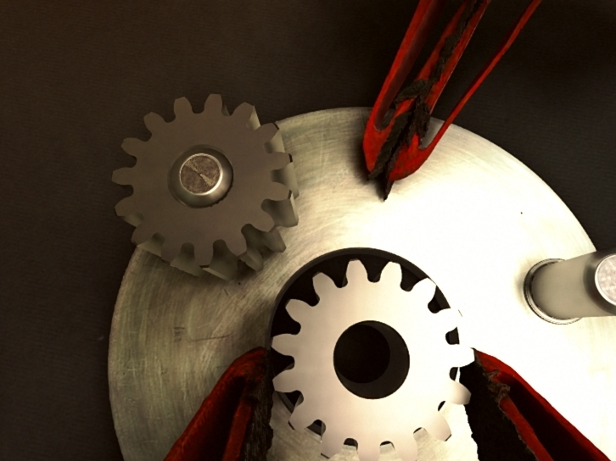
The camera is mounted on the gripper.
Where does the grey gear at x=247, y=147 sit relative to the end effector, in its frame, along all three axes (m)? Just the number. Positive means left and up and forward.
(0.028, 0.050, 0.017)
